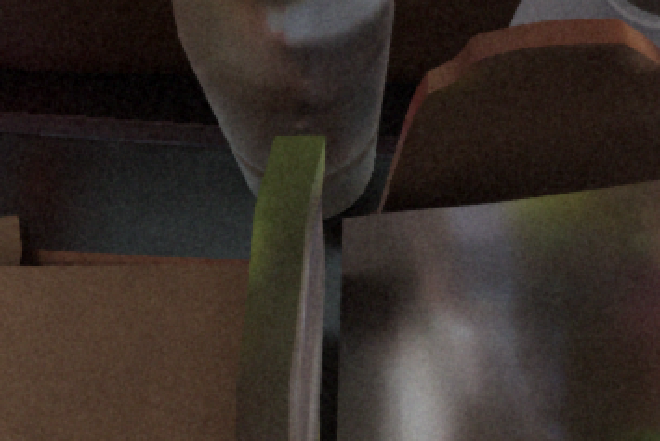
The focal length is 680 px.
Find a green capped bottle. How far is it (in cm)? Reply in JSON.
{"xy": [276, 19], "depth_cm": 13.7}
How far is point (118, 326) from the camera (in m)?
0.120
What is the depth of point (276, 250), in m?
0.077
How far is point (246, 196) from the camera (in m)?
0.278
